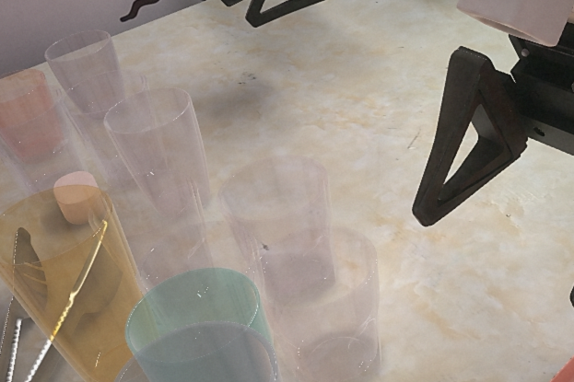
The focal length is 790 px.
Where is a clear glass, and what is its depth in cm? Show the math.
Pixel: (322, 324)
Opposite edges: (272, 332), (379, 287)
Size in the image = √((379 − 272)² + (332 − 287)²) = 116 px
Real size ≈ 7.4 cm
Distance from the camera = focal length × real size / size in the image = 790 × 7.4 / 116 = 50.4 cm
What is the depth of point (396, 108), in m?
0.809
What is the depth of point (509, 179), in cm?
69.0
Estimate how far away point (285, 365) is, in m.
0.571
